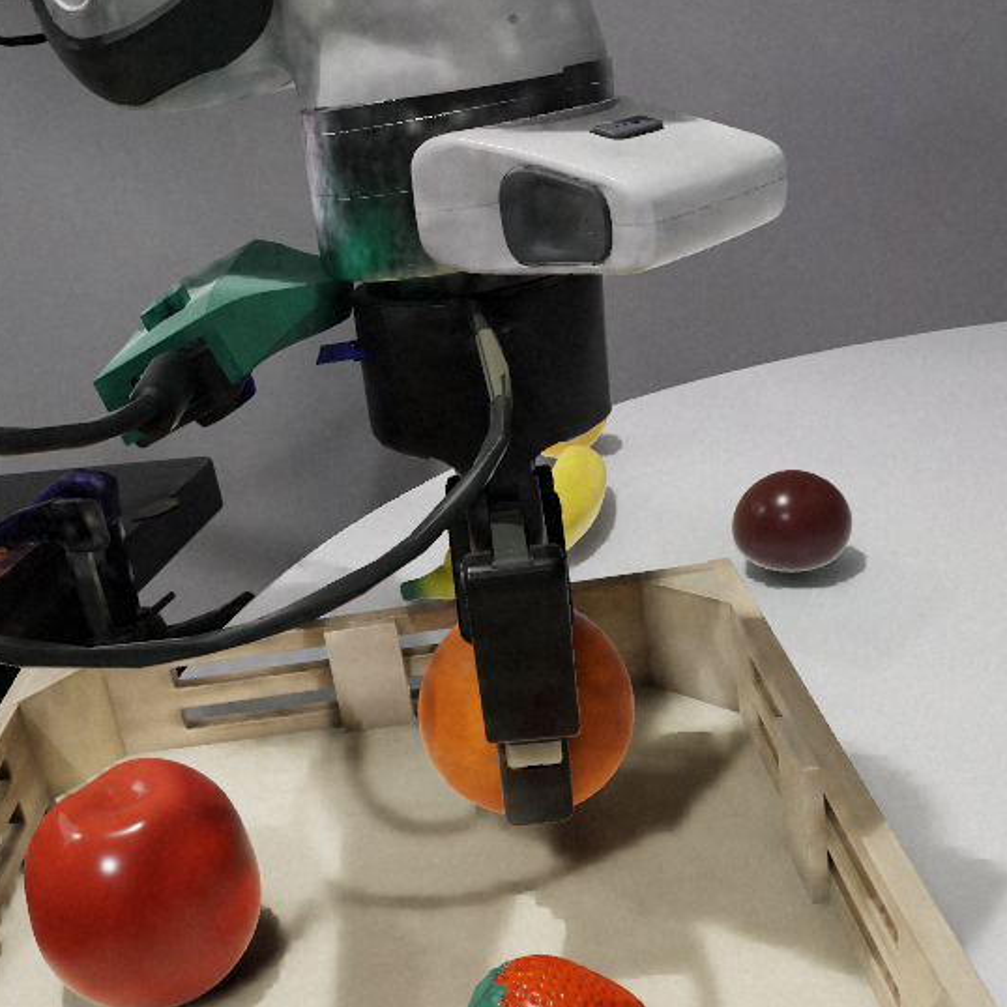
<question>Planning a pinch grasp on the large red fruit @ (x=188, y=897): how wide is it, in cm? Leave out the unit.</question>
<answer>7.2</answer>
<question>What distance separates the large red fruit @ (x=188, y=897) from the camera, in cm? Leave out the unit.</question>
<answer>37.2</answer>
